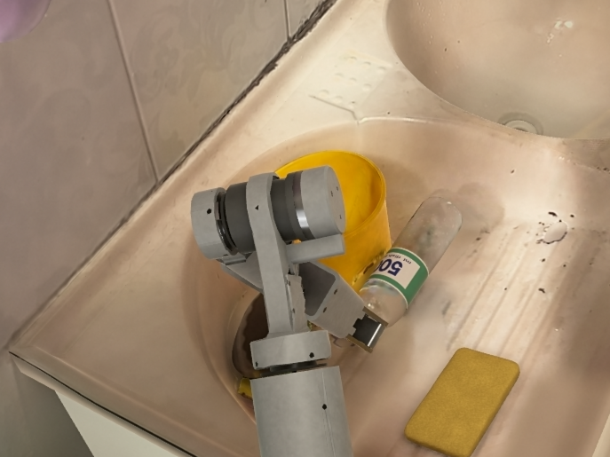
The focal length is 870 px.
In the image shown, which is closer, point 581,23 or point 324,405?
point 324,405

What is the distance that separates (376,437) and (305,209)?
0.377 m

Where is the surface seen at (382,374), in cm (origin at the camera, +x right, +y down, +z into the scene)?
(8.0, 15.2, 89.4)

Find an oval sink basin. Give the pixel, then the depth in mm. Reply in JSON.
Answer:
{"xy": [504, 13], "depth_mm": 1336}

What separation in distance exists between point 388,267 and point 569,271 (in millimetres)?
195

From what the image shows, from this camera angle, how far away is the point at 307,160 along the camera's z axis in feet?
3.325

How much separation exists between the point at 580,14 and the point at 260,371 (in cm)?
78.4

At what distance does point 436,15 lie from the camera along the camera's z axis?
1.285 metres

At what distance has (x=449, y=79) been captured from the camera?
52.21 inches

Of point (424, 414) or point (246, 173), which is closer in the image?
point (424, 414)

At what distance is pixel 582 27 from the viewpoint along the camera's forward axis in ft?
4.342

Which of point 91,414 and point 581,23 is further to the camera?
point 581,23

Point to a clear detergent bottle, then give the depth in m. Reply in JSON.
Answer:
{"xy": [387, 303], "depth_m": 0.902}

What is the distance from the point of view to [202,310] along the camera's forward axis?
2.880ft

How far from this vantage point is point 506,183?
1018 millimetres

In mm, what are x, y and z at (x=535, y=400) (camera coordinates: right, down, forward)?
(221, 165, 813)

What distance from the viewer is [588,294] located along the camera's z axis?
0.887 metres

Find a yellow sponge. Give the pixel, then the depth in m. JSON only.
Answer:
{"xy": [475, 403], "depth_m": 0.814}

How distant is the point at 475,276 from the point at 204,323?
11.95 inches

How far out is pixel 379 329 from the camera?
800mm
